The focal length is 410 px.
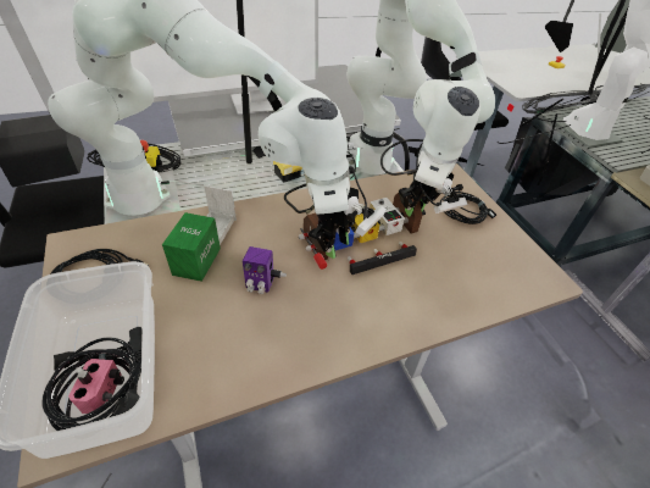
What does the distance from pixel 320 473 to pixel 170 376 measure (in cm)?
93.6

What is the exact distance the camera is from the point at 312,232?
2.853 feet

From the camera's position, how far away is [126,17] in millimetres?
776

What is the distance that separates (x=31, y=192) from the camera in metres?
1.798

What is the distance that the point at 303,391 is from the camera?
0.797 m

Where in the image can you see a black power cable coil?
(135, 338)

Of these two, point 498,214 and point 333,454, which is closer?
point 498,214

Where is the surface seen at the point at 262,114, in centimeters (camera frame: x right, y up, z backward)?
(-25.4, 53.7, -171.9)

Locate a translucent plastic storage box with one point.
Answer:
(16, 412)

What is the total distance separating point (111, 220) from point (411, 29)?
3.476ft

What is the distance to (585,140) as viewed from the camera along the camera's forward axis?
1838 mm

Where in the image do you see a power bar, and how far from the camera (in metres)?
(388, 256), 1.017 metres

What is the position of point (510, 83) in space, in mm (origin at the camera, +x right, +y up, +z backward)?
(1004, 867, -2172)

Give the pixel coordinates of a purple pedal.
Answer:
(253, 260)

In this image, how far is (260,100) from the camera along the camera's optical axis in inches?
69.33

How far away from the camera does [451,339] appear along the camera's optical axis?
0.893 meters

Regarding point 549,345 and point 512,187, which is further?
point 512,187

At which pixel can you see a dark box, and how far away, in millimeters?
(22, 165), 1486 millimeters

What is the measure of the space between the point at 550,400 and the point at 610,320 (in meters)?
0.600

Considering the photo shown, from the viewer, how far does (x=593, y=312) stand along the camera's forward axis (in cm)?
207.8

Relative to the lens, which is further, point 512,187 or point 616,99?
point 512,187

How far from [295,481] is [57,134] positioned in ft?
4.735
